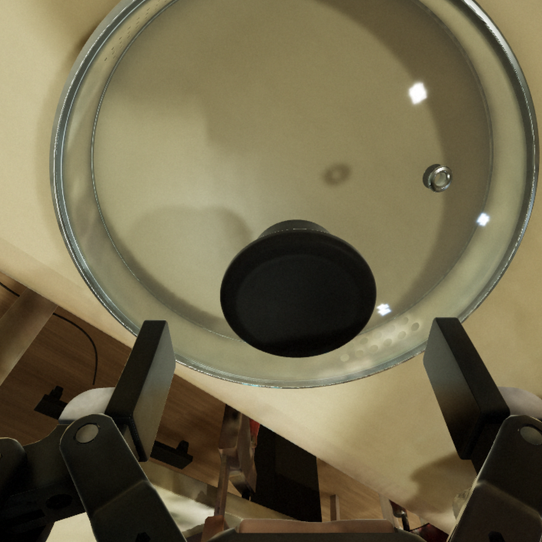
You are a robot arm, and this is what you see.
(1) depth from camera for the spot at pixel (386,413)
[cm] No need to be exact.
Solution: 30 cm
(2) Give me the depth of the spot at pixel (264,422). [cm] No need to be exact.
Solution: 31 cm
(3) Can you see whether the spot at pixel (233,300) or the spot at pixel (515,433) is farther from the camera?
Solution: The spot at pixel (233,300)
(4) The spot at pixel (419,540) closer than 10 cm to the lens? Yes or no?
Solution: Yes
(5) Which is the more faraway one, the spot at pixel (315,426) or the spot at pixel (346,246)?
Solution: The spot at pixel (315,426)
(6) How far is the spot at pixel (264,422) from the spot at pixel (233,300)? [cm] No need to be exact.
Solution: 20 cm
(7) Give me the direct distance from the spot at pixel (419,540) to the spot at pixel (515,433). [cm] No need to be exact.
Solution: 3 cm
